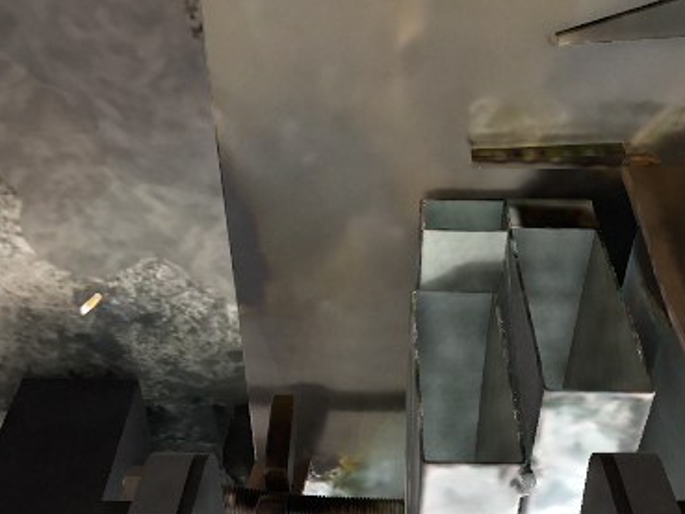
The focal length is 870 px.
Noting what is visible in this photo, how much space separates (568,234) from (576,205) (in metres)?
0.020

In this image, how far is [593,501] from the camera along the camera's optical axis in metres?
0.097

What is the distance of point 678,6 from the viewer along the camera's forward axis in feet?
1.038

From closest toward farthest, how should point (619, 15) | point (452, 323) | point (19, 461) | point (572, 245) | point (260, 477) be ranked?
point (619, 15) → point (572, 245) → point (452, 323) → point (260, 477) → point (19, 461)

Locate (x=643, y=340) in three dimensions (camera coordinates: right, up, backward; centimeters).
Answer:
(10.8, -3.0, -30.5)

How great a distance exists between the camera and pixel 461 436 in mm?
434

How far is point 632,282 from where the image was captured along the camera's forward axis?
1.034 feet

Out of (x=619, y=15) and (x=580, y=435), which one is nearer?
(x=580, y=435)

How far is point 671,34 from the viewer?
0.323 metres

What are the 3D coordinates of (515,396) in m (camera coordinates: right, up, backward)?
(0.066, -0.053, -0.327)

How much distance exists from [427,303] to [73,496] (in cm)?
68.5

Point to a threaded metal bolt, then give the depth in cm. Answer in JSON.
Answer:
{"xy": [325, 507], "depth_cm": 40.8}

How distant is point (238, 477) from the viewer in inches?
38.92

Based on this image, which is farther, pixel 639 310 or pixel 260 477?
pixel 260 477

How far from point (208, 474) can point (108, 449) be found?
94.0 cm

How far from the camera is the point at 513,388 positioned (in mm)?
329

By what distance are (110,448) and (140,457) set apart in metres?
0.099

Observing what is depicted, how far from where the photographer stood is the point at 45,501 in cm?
93.1
